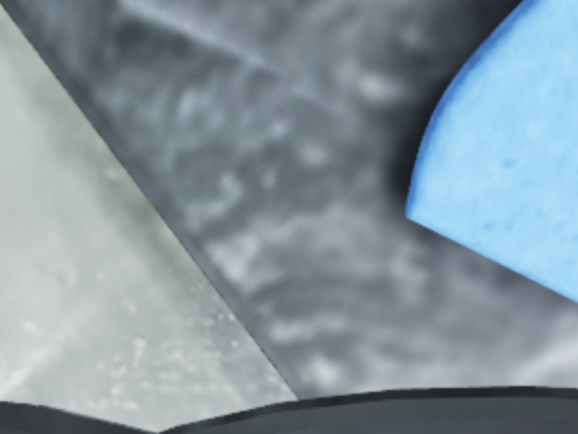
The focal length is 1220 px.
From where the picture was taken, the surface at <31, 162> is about 47.2 centimeters away.
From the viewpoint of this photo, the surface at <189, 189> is 33.5 centimeters away.
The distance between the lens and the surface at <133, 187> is 46.3 centimeters.
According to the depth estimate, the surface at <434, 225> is 31.5 centimeters from the camera.
